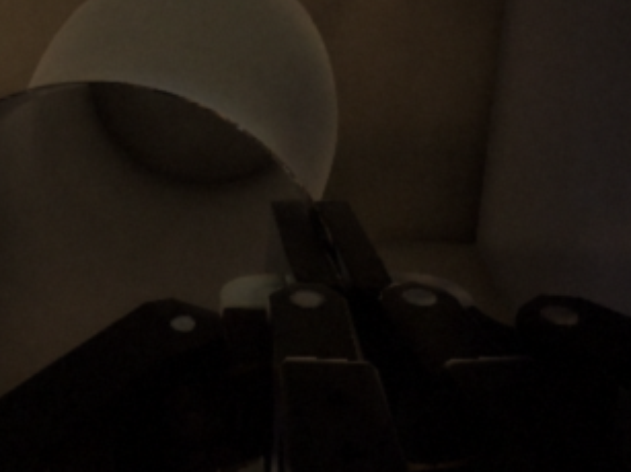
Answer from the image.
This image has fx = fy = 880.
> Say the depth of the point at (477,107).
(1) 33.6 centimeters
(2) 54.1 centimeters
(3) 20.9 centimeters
1
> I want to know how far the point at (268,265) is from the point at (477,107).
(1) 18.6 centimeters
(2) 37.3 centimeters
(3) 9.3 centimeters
1
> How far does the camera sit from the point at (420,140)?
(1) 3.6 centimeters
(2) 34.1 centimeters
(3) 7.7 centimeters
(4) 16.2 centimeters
2
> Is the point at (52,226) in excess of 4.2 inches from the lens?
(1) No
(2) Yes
2
